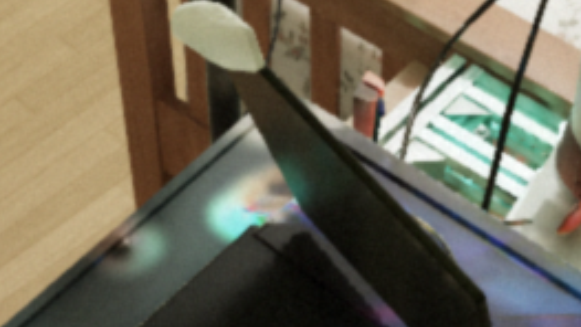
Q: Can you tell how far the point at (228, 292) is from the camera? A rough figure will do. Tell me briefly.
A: Its depth is about 1.5 metres.
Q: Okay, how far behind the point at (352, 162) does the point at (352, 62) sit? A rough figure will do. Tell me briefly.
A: Looks like 0.9 metres.
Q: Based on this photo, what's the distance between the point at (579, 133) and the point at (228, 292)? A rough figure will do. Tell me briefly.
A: Roughly 0.4 metres.
